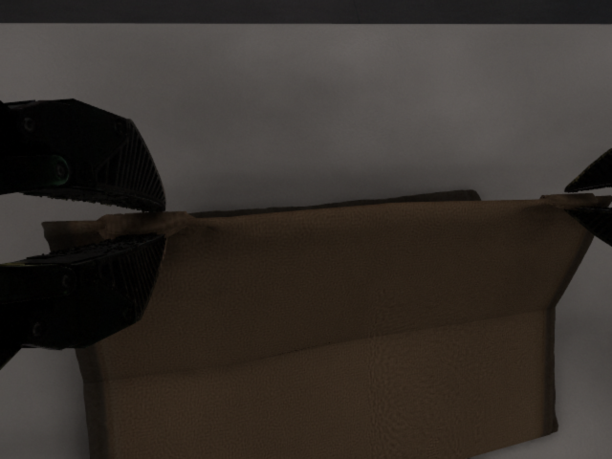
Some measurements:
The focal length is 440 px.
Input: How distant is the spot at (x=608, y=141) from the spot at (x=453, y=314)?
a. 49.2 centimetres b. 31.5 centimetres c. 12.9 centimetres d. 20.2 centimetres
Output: b
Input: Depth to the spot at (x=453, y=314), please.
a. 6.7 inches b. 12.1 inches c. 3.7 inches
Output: b
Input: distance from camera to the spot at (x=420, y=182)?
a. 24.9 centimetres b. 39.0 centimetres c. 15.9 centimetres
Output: b
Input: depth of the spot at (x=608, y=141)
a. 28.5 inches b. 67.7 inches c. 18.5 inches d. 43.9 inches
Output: c
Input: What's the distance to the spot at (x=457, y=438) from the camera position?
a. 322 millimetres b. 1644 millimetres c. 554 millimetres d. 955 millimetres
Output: a
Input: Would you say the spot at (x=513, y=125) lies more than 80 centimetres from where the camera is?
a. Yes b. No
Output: b
